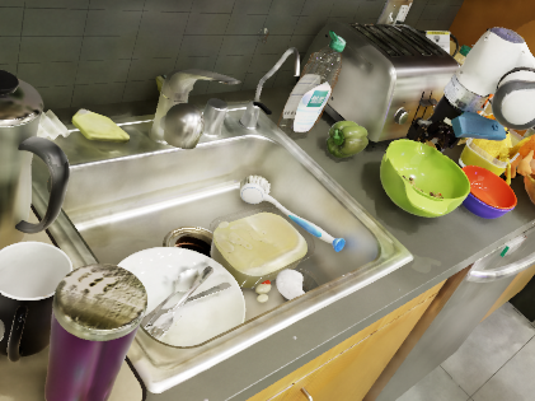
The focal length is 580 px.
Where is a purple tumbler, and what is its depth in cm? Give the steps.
Location: (83, 345)
Edges: (51, 329), (134, 337)
Size in the image = √((134 − 51)² + (337 − 329)²) = 83 px
True size ≈ 7.4 cm
Depth = focal length × true size / size in the image = 580 × 7.4 / 83 = 51.7 cm
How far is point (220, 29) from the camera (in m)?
1.159
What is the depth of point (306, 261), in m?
1.136
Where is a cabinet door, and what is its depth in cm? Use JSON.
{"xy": [352, 368], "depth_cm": 116.3}
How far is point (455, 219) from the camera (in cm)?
122.5
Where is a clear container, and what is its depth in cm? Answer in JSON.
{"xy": [252, 239], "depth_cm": 106.6}
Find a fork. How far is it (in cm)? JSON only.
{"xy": [207, 273], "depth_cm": 97.3}
